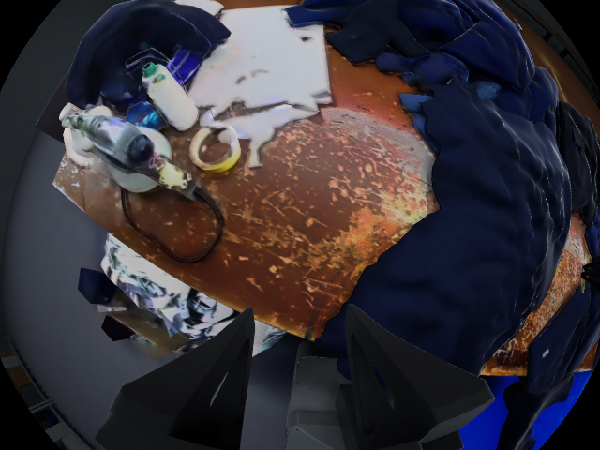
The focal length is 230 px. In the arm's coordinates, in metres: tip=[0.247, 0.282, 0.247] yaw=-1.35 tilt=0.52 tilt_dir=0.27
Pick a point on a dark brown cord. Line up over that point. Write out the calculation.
Dark brown cord: at (208, 252)
Going straight down, the gripper lands at: (302, 279)
Gap right in the picture: about -0.136 m
Gap up in the picture: about 0.035 m
Picture right, in the arm's axes = (cos(yaw), sin(yaw)) = (cos(-1.35), sin(-1.35)) = (0.219, -0.976)
Picture up, in the arm's axes = (-sin(yaw), cos(yaw)) = (0.976, 0.219)
Move = gap right * picture right + gap up * picture up = -0.136 * (0.219, -0.976) + 0.035 * (0.976, 0.219) = (0.004, 0.140) m
New position = tip + move = (0.247, 0.282) + (0.004, 0.140) = (0.251, 0.422) m
Distance to move = sqrt(0.004^2 + 0.140^2) = 0.140 m
Already lined up (within 0.02 m)? 0.140 >= 0.02, so no
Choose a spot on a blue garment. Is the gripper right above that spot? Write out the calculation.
Blue garment: at (415, 109)
Going straight down, the gripper lands at: (302, 279)
Gap right in the picture: about 0.209 m
Gap up in the picture: about 0.294 m
Picture right, in the arm's axes = (cos(yaw), sin(yaw)) = (cos(-1.35), sin(-1.35)) = (0.219, -0.976)
Picture up, in the arm's axes = (-sin(yaw), cos(yaw)) = (0.976, 0.219)
Move = gap right * picture right + gap up * picture up = 0.209 * (0.219, -0.976) + 0.294 * (0.976, 0.219) = (0.333, -0.140) m
New position = tip + move = (0.247, 0.282) + (0.333, -0.140) = (0.580, 0.142) m
Distance to move = sqrt(0.333^2 + (-0.140)^2) = 0.361 m
Lined up (within 0.02 m)? 0.361 >= 0.02, so no
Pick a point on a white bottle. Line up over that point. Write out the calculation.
White bottle: at (167, 97)
Going straight down, the gripper lands at: (302, 279)
Gap right in the picture: about -0.205 m
Gap up in the picture: about 0.257 m
Picture right, in the arm's axes = (cos(yaw), sin(yaw)) = (cos(-1.35), sin(-1.35)) = (0.219, -0.976)
Picture up, in the arm's axes = (-sin(yaw), cos(yaw)) = (0.976, 0.219)
Move = gap right * picture right + gap up * picture up = -0.205 * (0.219, -0.976) + 0.257 * (0.976, 0.219) = (0.206, 0.256) m
New position = tip + move = (0.247, 0.282) + (0.206, 0.256) = (0.453, 0.538) m
Distance to move = sqrt(0.206^2 + 0.256^2) = 0.329 m
Already lined up (within 0.02 m)? 0.329 >= 0.02, so no
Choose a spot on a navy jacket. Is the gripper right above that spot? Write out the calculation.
Navy jacket: at (485, 270)
Going straight down, the gripper lands at: (302, 279)
Gap right in the picture: about 0.274 m
Gap up in the picture: about 0.003 m
Picture right, in the arm's axes = (cos(yaw), sin(yaw)) = (cos(-1.35), sin(-1.35)) = (0.219, -0.976)
Picture up, in the arm's axes = (-sin(yaw), cos(yaw)) = (0.976, 0.219)
Move = gap right * picture right + gap up * picture up = 0.274 * (0.219, -0.976) + 0.003 * (0.976, 0.219) = (0.063, -0.267) m
New position = tip + move = (0.247, 0.282) + (0.063, -0.267) = (0.310, 0.015) m
Distance to move = sqrt(0.063^2 + (-0.267)^2) = 0.274 m
Lined up (within 0.02 m)? 0.274 >= 0.02, so no
